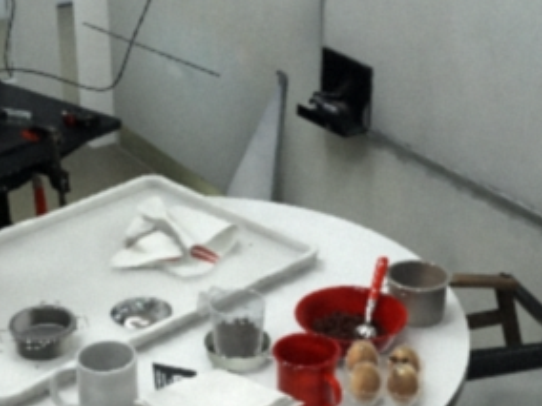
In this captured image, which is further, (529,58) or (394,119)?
(394,119)

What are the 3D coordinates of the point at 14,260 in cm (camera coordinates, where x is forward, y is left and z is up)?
(207.5, 43.6, -9.7)

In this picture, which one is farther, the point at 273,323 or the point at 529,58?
the point at 529,58

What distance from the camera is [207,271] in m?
2.032

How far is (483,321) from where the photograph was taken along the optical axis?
2374 millimetres

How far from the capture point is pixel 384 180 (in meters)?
3.069

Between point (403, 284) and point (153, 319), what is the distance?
39.5 cm

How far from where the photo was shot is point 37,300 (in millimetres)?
1952

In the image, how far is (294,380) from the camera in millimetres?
1661

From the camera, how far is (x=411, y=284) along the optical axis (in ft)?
6.396

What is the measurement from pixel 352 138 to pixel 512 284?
891 mm

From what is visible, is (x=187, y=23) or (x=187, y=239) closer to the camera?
(x=187, y=239)

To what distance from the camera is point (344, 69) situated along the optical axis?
3.070 metres

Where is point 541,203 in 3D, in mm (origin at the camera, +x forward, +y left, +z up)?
(2601, -562, 1)

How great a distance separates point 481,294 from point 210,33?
1250 mm

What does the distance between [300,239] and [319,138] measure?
1.214 meters

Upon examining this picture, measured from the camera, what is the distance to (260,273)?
203.3 cm
